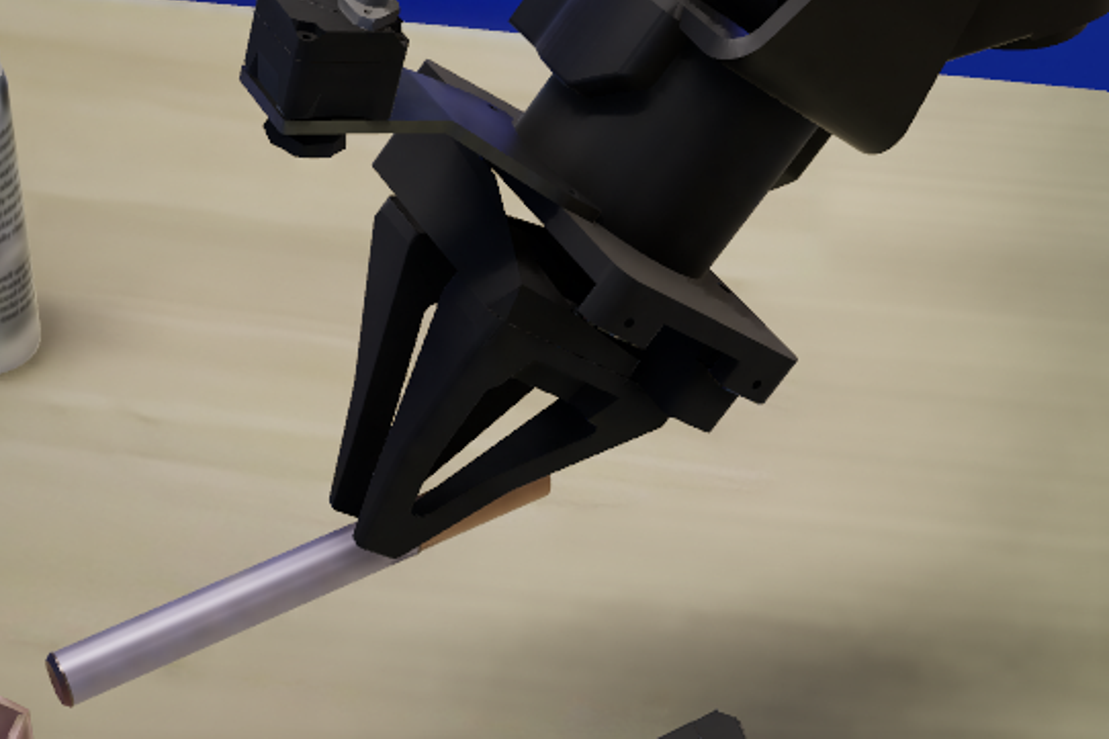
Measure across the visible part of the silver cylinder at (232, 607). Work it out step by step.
True size ≈ 1.3 cm
Endpoints: (220, 579), (243, 631)
Apparent size = √((243 − 220)² + (631 − 579)²) = 57 px
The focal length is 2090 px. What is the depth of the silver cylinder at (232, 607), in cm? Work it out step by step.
Depth = focal length × true size ÷ apparent size = 2090 × 1.3 ÷ 57 = 47.7 cm
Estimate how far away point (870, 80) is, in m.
0.46
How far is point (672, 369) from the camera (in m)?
0.48
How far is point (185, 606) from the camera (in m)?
0.50
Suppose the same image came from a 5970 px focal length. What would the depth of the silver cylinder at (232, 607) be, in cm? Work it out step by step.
Depth = focal length × true size ÷ apparent size = 5970 × 1.3 ÷ 57 = 136.2 cm
